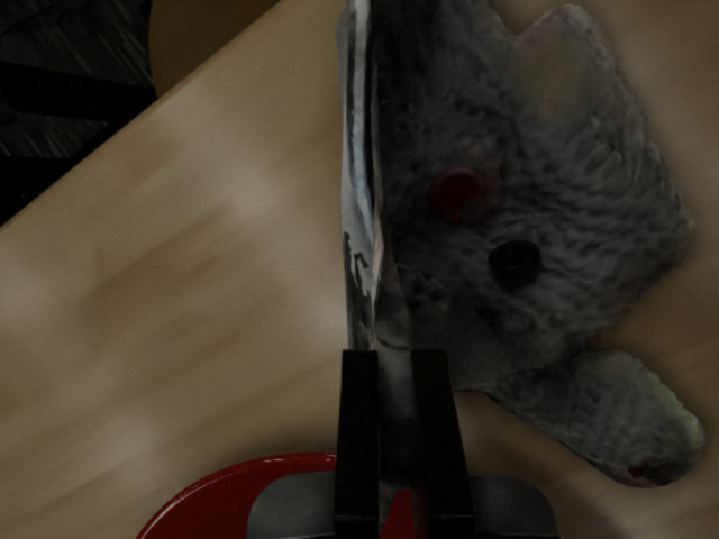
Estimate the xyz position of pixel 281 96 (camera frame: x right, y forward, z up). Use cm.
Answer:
(-3.1, 24.5, 6.8)

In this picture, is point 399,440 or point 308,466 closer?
point 399,440

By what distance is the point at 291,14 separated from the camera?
0.781 ft

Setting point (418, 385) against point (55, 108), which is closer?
point (418, 385)

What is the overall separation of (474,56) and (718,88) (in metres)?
0.076

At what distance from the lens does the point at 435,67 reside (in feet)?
0.687

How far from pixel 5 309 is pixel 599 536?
0.291 meters

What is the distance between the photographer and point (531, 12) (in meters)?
0.208

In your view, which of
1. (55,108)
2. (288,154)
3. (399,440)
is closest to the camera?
(399,440)

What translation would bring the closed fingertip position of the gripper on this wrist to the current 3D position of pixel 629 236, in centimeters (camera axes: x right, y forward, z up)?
(8.2, 8.1, 3.4)

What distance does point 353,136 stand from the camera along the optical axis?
12.6 centimetres

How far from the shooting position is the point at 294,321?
258 mm

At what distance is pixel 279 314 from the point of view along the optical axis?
260 mm

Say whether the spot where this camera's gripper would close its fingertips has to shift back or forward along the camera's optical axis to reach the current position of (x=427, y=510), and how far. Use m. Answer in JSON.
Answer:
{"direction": "back", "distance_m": 0.034}

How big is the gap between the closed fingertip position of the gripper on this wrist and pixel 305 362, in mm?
142

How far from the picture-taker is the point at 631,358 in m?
0.208

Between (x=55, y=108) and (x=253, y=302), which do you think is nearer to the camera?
(x=253, y=302)

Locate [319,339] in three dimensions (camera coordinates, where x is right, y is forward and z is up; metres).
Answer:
(-0.016, 0.255, -0.029)

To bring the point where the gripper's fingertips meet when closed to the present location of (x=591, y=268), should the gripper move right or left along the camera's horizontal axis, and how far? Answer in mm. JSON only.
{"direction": "right", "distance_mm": 71}

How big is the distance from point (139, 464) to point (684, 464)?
23.6 cm

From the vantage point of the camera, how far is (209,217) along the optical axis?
0.869 feet

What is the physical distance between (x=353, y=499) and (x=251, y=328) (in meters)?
0.185

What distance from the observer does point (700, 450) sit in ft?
0.675

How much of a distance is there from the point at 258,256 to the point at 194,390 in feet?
0.235

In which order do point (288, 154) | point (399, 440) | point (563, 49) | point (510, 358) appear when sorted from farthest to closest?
point (288, 154)
point (510, 358)
point (563, 49)
point (399, 440)

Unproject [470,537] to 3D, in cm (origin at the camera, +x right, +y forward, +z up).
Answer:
(1.5, 8.2, -3.6)

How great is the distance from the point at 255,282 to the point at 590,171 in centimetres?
13.9
